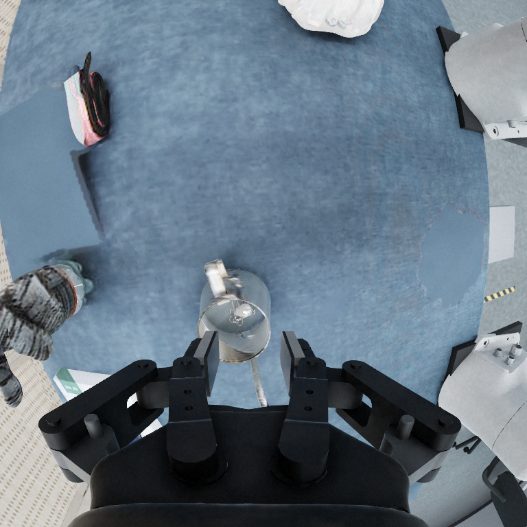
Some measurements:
- the spot at pixel (x=58, y=287) from fingertips, gripper axes: left 19.6 cm / up 1.6 cm / forward 7.9 cm
- the spot at pixel (x=360, y=241) alignment move from the gripper axis: right 12.5 cm / up 5.5 cm
- Euclidean distance to the spot at pixel (x=112, y=215) from fingertips: 22.4 cm
- approach-axis distance from the gripper tips to the spot at pixel (x=360, y=241): 14.8 cm
